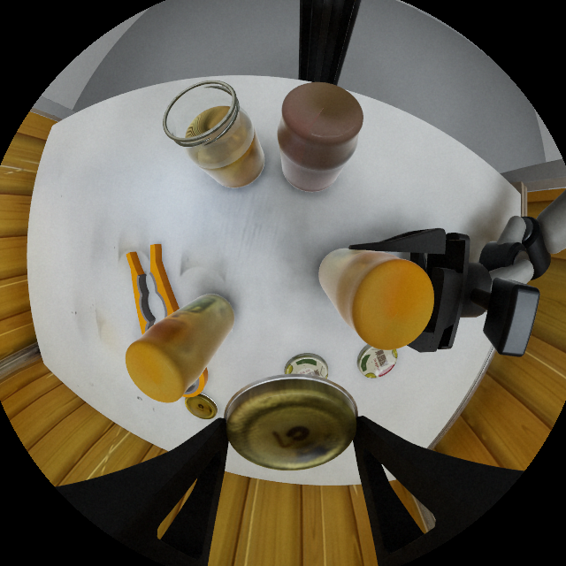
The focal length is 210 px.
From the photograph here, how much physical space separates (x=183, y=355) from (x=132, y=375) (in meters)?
0.048

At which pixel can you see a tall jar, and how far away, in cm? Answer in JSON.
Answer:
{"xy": [147, 363], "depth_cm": 11.3}

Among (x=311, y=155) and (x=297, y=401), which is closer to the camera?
(x=297, y=401)

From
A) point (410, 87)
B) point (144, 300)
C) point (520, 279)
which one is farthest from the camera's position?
point (410, 87)

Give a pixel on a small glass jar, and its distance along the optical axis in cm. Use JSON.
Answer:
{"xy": [202, 122], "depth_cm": 12.7}

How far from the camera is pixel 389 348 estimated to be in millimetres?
104

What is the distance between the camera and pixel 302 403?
0.219 ft

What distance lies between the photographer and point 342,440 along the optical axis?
0.229ft

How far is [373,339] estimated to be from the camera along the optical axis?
0.102m

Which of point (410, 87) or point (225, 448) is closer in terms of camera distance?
point (225, 448)

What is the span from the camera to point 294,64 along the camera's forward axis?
0.754 metres

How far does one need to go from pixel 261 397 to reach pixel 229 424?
21 mm

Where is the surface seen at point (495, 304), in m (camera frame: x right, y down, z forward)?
(0.137, 0.014, 0.086)

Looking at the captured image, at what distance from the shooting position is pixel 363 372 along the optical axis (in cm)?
24.9

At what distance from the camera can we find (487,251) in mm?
156

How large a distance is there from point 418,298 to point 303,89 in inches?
5.71

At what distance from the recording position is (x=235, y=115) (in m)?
0.105

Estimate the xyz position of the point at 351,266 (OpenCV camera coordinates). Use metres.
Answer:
(0.042, -0.010, 0.124)

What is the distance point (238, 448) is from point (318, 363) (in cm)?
19.1
